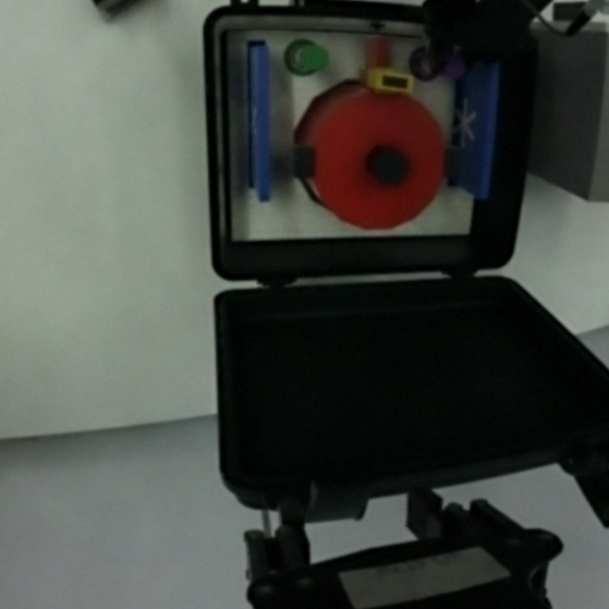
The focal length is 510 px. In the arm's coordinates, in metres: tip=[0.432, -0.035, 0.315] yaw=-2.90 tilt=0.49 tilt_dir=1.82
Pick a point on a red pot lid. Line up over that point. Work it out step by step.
Red pot lid: at (381, 177)
Going straight down, the gripper lands at: (268, 235)
Offset right in the image ~ 0.079 m
Offset up in the image ~ 0.072 m
Image right, in the arm's axes = (cos(yaw), sin(yaw)) = (cos(-2.90), sin(-2.90)) = (-0.971, -0.239)
Image up, in the arm's axes = (-sin(yaw), cos(yaw)) = (0.239, -0.971)
Move = offset right * image right + offset up * image up = 0.079 * (-0.971, -0.239) + 0.072 * (0.239, -0.971) = (-0.060, -0.089) m
Goal = tip + move = (0.432, -0.035) + (-0.060, -0.089) = (0.372, -0.124) m
Length of the move = sqrt((-0.060)**2 + (-0.089)**2) = 0.107 m
Lined up before moving (within 0.02 m)? 0.107 >= 0.02, so no
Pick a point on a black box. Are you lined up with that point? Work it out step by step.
Black box: at (308, 384)
Going straight down, the gripper lands at: (268, 235)
Offset right in the image ~ 0.012 m
Offset up in the image ~ -0.053 m
Image right, in the arm's axes = (cos(yaw), sin(yaw)) = (cos(-2.90), sin(-2.90)) = (-0.971, -0.239)
Image up, in the arm's axes = (-sin(yaw), cos(yaw)) = (0.239, -0.971)
Move = offset right * image right + offset up * image up = 0.012 * (-0.971, -0.239) + (-0.053) * (0.239, -0.971) = (-0.024, 0.049) m
Goal = tip + move = (0.432, -0.035) + (-0.024, 0.049) = (0.408, 0.014) m
Length of the move = sqrt((-0.024)**2 + 0.049**2) = 0.055 m
Lined up (within 0.02 m)? 0.055 >= 0.02, so no
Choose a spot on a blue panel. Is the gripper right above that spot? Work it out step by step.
Blue panel: at (262, 61)
Going straight down, the gripper lands at: (268, 235)
Offset right in the image ~ -0.009 m
Offset up in the image ~ 0.157 m
Image right, in the arm's axes = (cos(yaw), sin(yaw)) = (cos(-2.90), sin(-2.90)) = (-0.971, -0.239)
Image up, in the arm's axes = (-sin(yaw), cos(yaw)) = (0.239, -0.971)
Move = offset right * image right + offset up * image up = -0.009 * (-0.971, -0.239) + 0.157 * (0.239, -0.971) = (0.046, -0.150) m
Goal = tip + move = (0.432, -0.035) + (0.046, -0.150) = (0.478, -0.185) m
Length of the move = sqrt(0.046**2 + (-0.150)**2) = 0.157 m
Lined up (within 0.02 m)? 0.157 >= 0.02, so no
